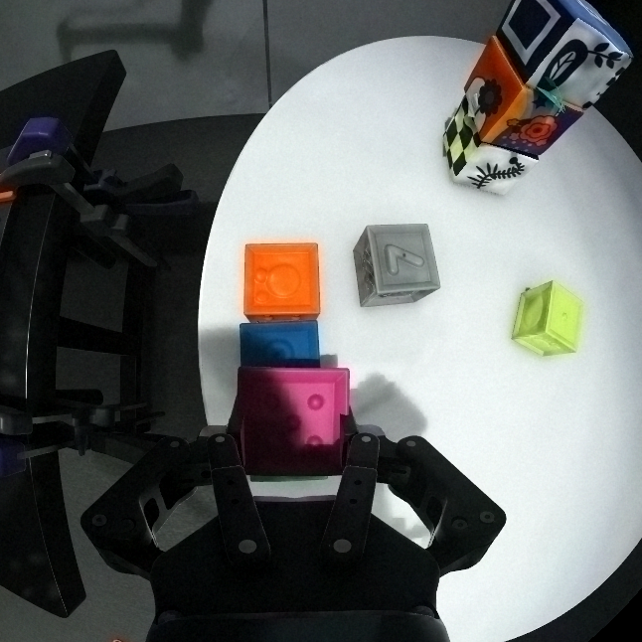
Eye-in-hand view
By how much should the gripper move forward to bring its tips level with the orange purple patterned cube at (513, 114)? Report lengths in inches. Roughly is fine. I'd say 2 in.
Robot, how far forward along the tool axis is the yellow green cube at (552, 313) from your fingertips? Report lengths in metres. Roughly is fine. 0.06 m ahead.
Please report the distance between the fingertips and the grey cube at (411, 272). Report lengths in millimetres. About 137 mm from the grey cube at (411, 272).
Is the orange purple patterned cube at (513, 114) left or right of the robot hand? Easy: right.
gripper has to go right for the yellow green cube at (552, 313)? yep
